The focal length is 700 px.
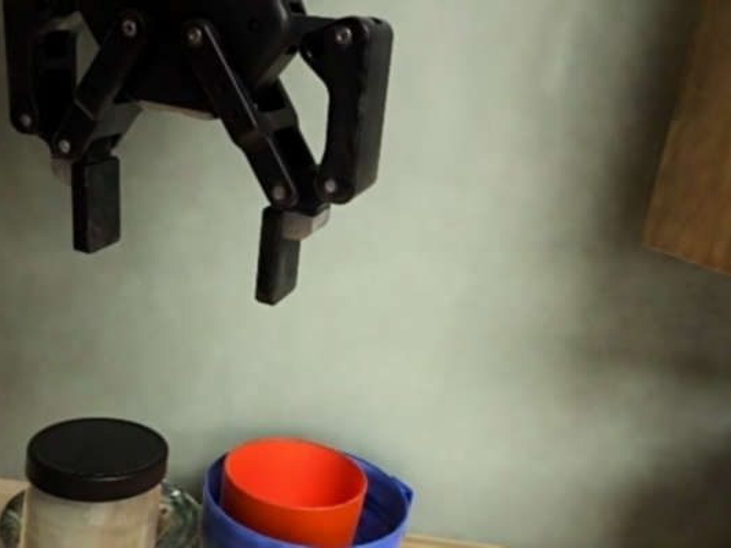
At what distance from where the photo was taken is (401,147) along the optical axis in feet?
1.264

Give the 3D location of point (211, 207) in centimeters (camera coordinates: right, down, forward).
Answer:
(-8.5, -3.7, 38.3)

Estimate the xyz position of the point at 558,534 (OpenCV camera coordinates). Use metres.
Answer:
(0.121, 0.164, 0.442)

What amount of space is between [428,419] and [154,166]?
8.49 inches

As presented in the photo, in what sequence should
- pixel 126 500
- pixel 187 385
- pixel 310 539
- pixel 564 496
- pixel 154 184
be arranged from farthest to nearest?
pixel 564 496 → pixel 187 385 → pixel 154 184 → pixel 310 539 → pixel 126 500

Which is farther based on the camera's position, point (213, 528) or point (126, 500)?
point (213, 528)

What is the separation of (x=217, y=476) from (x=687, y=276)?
293 mm

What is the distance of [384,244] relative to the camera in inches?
15.57

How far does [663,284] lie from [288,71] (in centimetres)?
24.8

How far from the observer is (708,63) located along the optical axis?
36.1cm

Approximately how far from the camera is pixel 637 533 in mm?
446

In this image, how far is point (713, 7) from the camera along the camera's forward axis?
36.5 cm

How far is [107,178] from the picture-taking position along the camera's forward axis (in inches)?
11.01

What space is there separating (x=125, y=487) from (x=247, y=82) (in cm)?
14.4

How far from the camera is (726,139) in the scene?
333 mm

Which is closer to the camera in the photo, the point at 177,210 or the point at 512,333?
the point at 177,210

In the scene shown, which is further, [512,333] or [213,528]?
[512,333]

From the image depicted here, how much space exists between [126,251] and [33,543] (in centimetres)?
18.1

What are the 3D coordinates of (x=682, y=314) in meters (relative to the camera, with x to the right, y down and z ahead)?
(0.188, 0.024, 0.419)

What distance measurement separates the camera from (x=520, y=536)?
0.440m

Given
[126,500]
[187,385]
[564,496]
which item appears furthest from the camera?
[564,496]

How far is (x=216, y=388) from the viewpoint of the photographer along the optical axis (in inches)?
15.91

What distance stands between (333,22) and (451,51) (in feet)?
0.580
